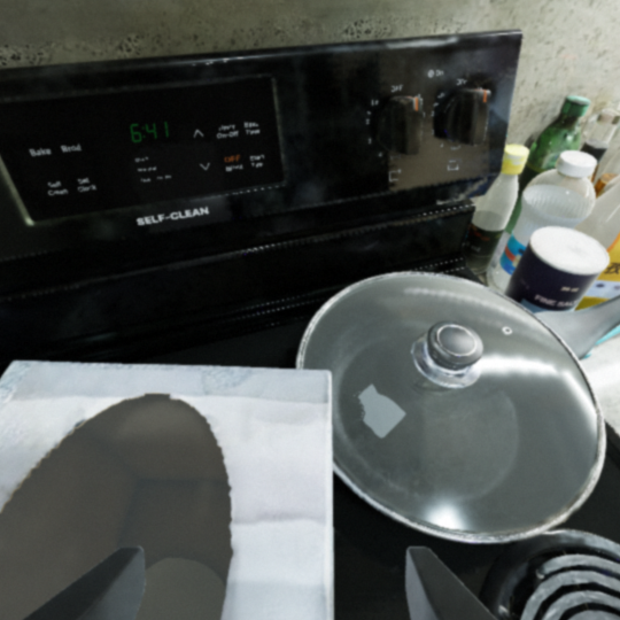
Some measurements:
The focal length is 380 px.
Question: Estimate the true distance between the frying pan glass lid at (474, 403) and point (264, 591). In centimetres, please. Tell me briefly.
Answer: 25.5 centimeters or so.

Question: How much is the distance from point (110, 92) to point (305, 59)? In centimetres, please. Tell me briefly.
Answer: roughly 16.4 centimeters

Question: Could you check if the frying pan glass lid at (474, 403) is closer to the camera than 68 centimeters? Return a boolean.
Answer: true

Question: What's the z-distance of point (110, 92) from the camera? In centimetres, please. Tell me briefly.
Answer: The camera is 29.8 centimeters from point (110, 92).

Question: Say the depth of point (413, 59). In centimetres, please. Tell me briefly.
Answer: About 34.4 centimeters.

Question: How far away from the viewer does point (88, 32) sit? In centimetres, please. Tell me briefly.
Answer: Maybe 35.1 centimeters.

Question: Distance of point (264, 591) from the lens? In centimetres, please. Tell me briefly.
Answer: Maybe 9.1 centimeters.

